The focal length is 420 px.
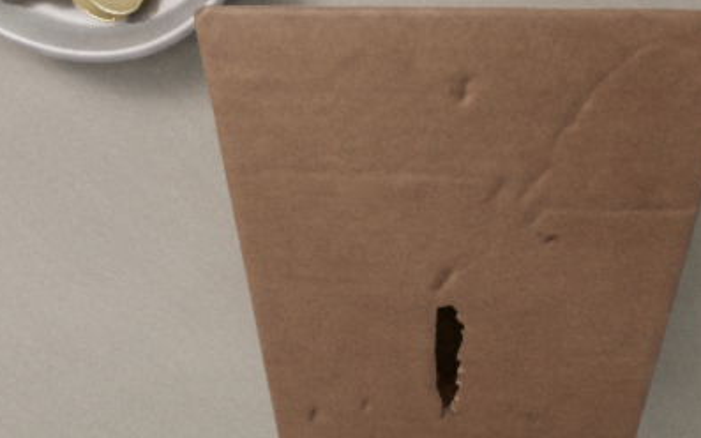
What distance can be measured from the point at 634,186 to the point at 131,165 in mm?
252

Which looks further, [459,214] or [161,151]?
[161,151]

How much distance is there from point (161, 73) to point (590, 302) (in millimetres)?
228

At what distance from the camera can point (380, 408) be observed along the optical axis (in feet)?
0.466

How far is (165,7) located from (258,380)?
0.704 feet

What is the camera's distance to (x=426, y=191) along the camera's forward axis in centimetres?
11.7

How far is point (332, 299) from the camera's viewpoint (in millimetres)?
135

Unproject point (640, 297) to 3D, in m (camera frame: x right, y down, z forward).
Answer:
(0.088, 0.023, 0.106)

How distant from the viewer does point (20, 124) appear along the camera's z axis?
0.911 ft

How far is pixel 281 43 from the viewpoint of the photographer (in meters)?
0.118

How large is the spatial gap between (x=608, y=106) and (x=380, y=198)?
6.4cm

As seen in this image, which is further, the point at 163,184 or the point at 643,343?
the point at 163,184

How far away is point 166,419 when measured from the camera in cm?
32.4

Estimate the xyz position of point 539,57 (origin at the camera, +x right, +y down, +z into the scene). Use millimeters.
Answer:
(48, -38, 101)

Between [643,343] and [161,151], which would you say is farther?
[161,151]

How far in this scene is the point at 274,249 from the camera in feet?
0.444

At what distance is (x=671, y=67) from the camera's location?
9.2cm

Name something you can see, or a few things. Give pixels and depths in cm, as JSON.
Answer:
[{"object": "light grey plate", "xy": [67, 30], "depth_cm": 24.5}, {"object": "brown cardboard box", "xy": [505, 260], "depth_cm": 11.5}]
